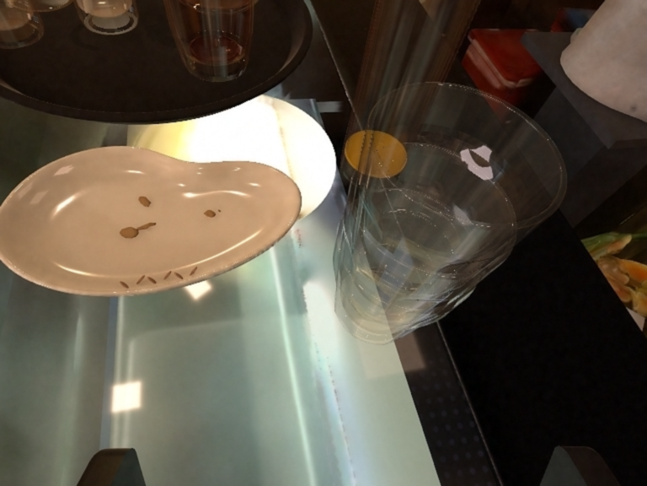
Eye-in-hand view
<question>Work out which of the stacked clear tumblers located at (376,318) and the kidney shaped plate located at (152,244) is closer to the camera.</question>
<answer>The stacked clear tumblers.</answer>
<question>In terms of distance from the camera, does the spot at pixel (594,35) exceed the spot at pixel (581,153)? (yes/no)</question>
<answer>No.</answer>
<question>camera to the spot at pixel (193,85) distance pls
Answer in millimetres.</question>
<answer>380 mm.</answer>
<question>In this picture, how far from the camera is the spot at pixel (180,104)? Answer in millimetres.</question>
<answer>363 mm.</answer>
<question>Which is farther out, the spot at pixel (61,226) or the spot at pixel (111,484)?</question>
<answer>The spot at pixel (61,226).</answer>
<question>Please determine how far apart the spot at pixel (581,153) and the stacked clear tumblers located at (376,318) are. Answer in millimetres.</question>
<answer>459 mm.</answer>
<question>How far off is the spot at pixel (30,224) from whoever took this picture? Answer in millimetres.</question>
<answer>257 mm.</answer>
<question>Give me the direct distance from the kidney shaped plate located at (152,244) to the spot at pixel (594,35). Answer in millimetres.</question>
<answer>502 mm.</answer>
